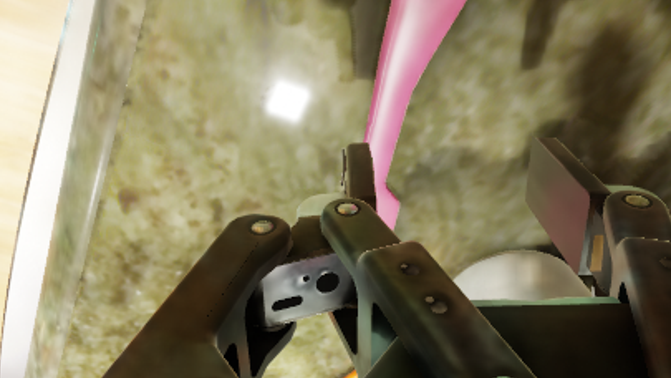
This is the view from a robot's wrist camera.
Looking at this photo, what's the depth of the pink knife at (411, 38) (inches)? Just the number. 6.6
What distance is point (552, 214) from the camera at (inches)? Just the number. 6.0
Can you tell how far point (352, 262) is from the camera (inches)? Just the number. 4.2
